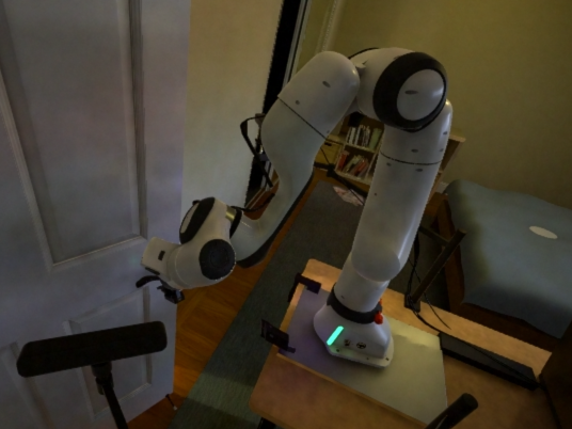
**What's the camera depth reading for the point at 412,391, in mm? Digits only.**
853

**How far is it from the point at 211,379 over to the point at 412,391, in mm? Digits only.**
1058

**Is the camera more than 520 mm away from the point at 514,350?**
yep

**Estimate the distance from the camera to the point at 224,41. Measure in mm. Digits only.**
1451

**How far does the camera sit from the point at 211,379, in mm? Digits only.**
1554

